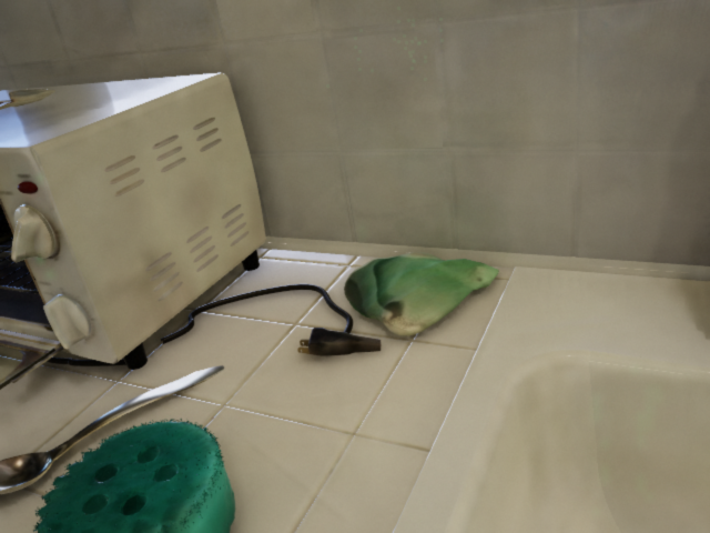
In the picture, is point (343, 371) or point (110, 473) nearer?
point (110, 473)

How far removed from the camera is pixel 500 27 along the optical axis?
1.596ft

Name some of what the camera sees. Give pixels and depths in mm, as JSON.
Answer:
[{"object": "metal spoon", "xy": [27, 464], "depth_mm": 427}, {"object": "black power plug", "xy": [348, 343], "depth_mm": 488}, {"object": "green cloth", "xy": [379, 293], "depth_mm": 536}]

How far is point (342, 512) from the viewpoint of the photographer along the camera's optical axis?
35.6cm

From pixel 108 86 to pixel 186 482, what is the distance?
45.0cm

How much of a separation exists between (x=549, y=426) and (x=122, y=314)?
1.142 ft

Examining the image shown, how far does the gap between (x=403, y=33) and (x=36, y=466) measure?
0.44 meters

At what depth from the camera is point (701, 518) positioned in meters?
0.46

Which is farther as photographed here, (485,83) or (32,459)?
(485,83)

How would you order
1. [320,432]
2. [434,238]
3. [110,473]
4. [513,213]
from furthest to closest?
[434,238]
[513,213]
[320,432]
[110,473]

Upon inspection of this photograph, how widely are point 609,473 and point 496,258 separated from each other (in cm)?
21.2

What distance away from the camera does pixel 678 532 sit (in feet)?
1.53

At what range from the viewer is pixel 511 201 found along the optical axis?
55.3cm

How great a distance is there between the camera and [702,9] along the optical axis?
425 mm

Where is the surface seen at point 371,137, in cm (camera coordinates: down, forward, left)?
(-12.4, 58.3, -1.5)

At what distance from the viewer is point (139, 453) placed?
36.5cm

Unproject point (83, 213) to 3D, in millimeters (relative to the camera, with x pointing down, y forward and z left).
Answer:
(-39, 450, 200)

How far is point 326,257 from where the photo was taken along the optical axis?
2.159 ft
